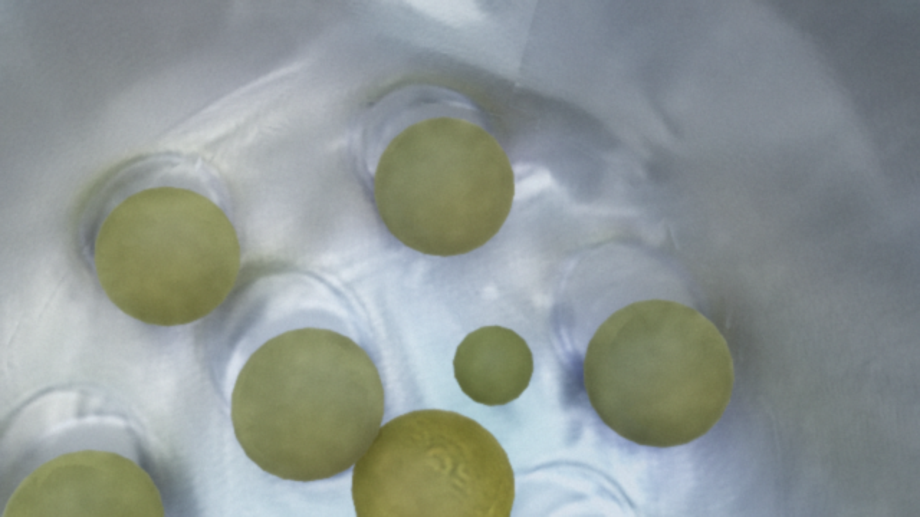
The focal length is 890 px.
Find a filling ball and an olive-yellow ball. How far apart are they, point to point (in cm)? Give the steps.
Filling ball: at (492, 372), depth ≈ 20.9 cm
Olive-yellow ball: at (144, 243), depth ≈ 20.2 cm
Difference across the image ≈ 8.5 cm
Depth difference = 20.9 - 20.2 = 0.7 cm
Straight-line distance = √(difference across the image² + depth difference²) = √(8.5² + 0.7²) = 8.5 cm
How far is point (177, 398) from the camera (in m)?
0.227
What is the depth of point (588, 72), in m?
0.210
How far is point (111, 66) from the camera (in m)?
0.192
